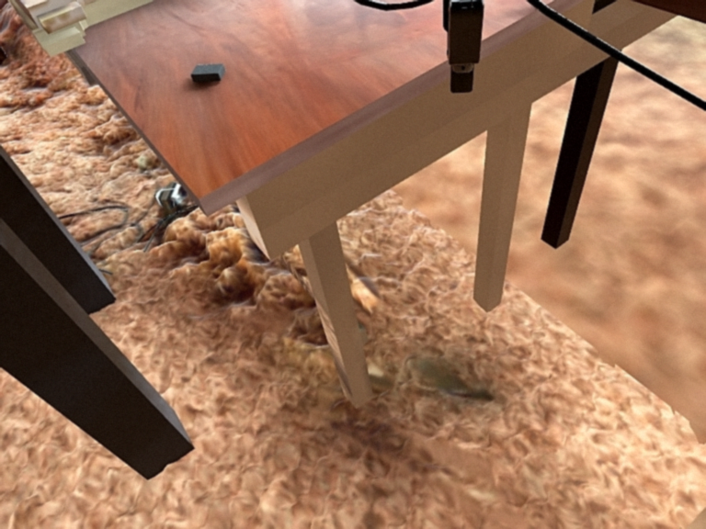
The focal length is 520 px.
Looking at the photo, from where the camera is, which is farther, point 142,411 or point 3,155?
point 3,155

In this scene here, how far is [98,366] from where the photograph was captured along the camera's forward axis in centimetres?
100.9

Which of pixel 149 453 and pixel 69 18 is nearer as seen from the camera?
pixel 69 18

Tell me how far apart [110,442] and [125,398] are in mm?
136

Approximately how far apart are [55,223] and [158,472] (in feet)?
2.43

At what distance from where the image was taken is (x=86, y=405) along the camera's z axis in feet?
3.44

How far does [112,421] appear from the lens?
112.0cm

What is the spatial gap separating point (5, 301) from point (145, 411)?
1.480 feet

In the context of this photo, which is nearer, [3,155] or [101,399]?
[101,399]

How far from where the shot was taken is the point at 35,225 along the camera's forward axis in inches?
56.35

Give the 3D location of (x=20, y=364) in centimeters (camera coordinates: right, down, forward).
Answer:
(-57.3, 17.2, 90.0)

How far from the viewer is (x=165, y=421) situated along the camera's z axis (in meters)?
1.23

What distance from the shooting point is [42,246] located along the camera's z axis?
147.9cm

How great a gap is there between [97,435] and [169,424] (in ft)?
0.55

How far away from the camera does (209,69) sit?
73.0 cm

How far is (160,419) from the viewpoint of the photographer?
3.980ft

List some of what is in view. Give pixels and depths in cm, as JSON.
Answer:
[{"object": "grey sanding sponge", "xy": [208, 75], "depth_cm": 72.4}]

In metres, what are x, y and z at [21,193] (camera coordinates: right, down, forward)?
(-0.864, -0.186, 1.361)
